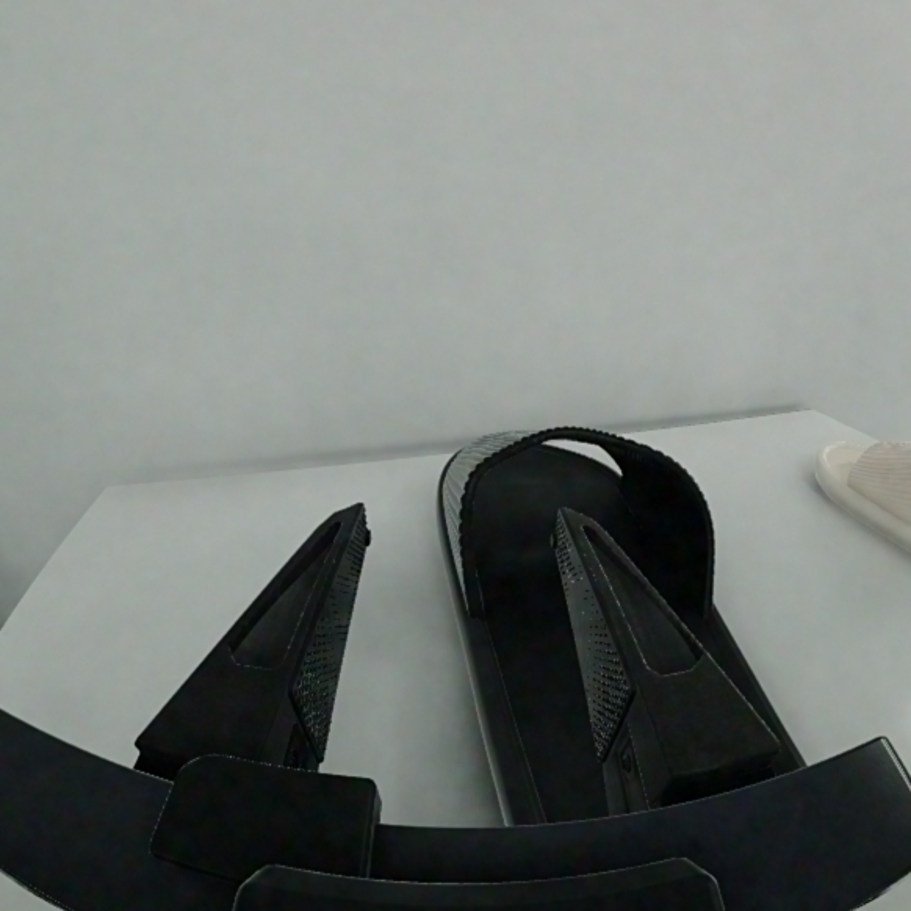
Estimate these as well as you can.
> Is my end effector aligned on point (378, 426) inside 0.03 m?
nope
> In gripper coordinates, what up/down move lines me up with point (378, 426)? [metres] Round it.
For the arm to point straight at point (378, 426), its up/down shift in the gripper frame is 0.05 m down.
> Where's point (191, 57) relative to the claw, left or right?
To line up with point (191, 57), the gripper must shift left.
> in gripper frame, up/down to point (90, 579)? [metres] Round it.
To line the gripper up with point (90, 579) in its own frame, it must move 0.07 m down.
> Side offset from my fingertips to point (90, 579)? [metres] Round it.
To line the gripper up with point (90, 579), it needs to move 0.18 m to the left.
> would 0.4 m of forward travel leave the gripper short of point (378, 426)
nope
